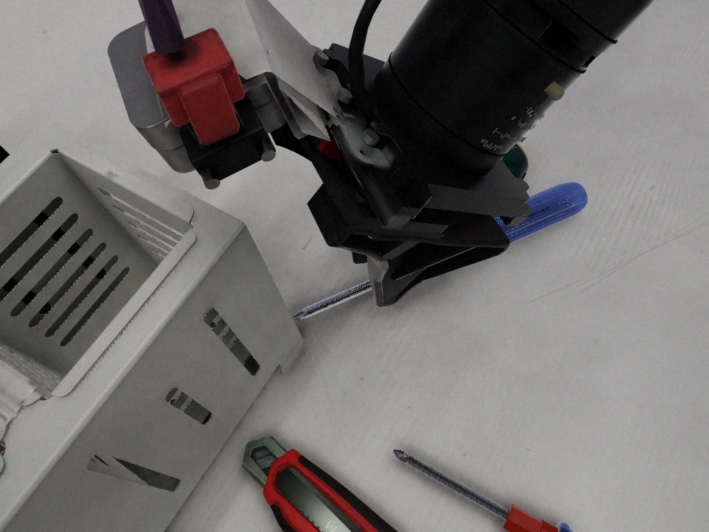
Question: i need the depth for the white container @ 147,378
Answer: around 193 mm

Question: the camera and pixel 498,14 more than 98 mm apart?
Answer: yes

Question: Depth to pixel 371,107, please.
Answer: around 182 mm

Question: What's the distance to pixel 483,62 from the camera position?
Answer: around 172 mm

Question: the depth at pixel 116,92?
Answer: around 425 mm

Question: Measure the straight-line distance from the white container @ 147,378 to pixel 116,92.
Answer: around 310 mm

